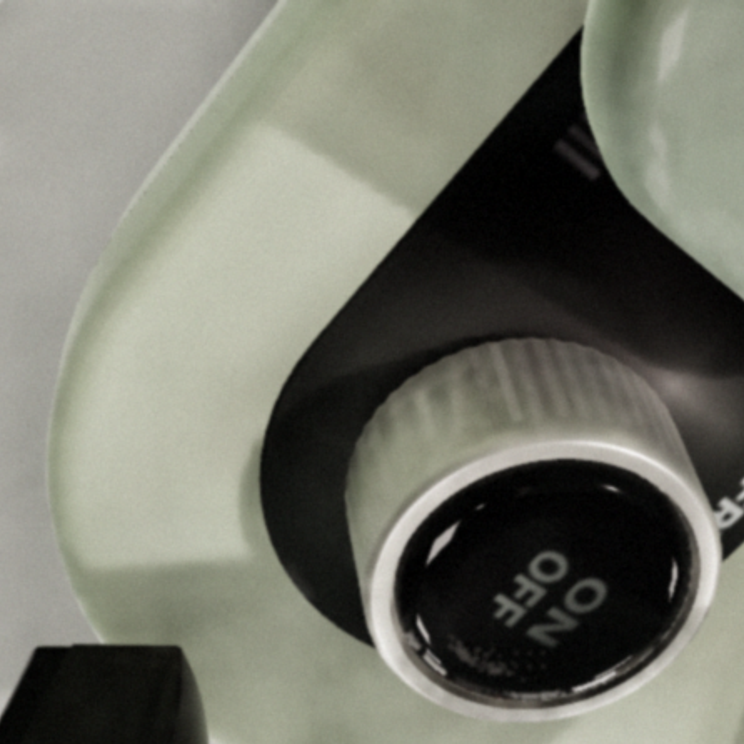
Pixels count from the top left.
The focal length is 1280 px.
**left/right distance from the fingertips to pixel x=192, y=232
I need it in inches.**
Left by 1.1 in.

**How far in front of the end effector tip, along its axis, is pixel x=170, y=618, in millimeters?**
~17 mm.

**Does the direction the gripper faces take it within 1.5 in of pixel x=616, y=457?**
Yep.

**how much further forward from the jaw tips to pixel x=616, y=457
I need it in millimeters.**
~8 mm.

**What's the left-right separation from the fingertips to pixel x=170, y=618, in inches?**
Left by 1.3 in.

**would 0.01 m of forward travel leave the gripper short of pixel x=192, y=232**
Yep.

